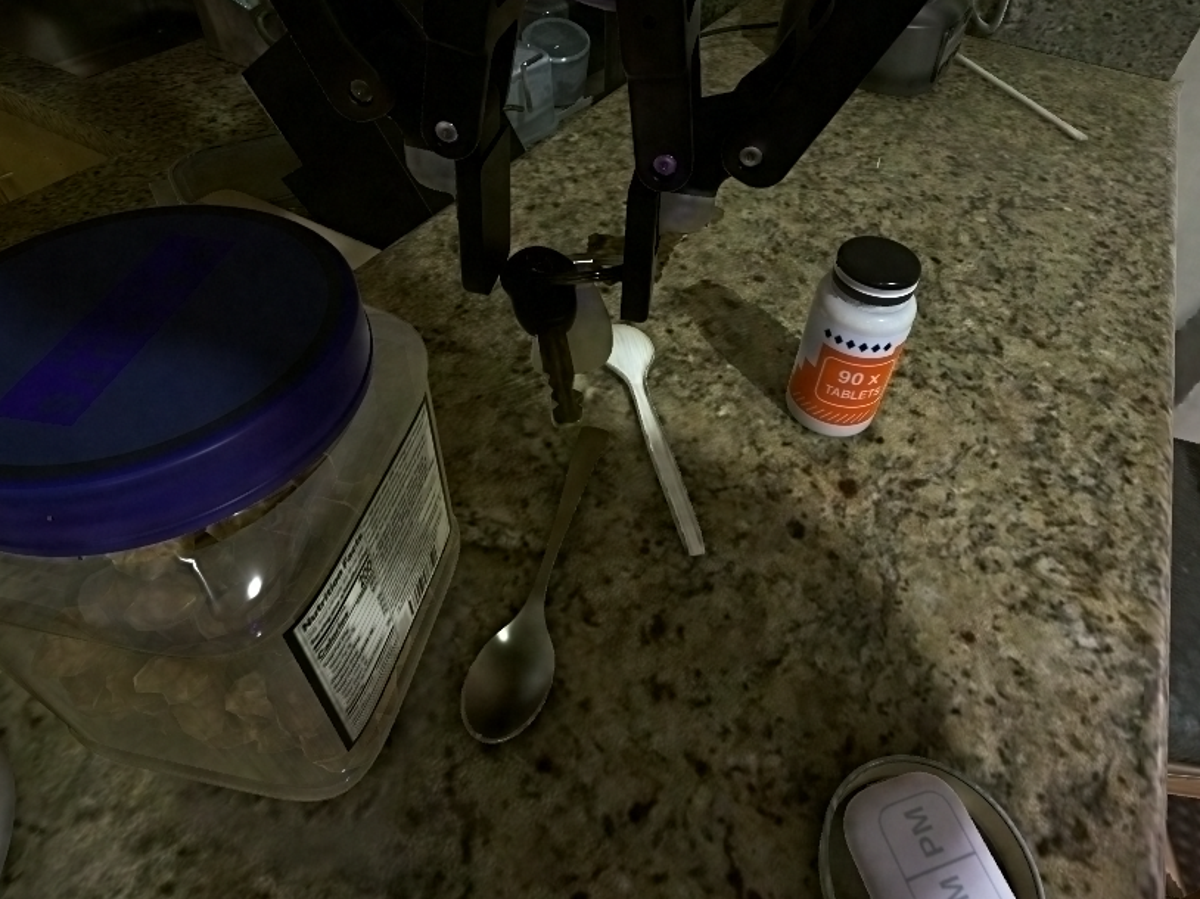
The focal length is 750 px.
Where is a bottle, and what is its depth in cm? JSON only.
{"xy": [861, 360], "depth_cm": 37.1}
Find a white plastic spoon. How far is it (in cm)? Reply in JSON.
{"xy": [637, 351], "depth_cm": 43.6}
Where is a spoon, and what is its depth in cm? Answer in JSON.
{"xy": [487, 706], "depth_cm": 29.0}
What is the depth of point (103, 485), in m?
0.161
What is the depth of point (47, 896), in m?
0.246
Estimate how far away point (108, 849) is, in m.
0.257
